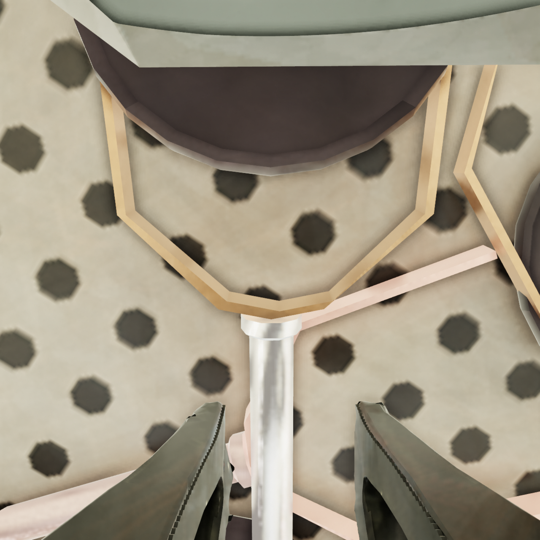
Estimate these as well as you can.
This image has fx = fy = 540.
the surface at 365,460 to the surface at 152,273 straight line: 5.9 cm
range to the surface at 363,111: 9.0 cm
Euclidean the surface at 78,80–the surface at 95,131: 1.0 cm
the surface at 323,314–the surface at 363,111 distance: 4.2 cm
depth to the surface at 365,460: 9.1 cm
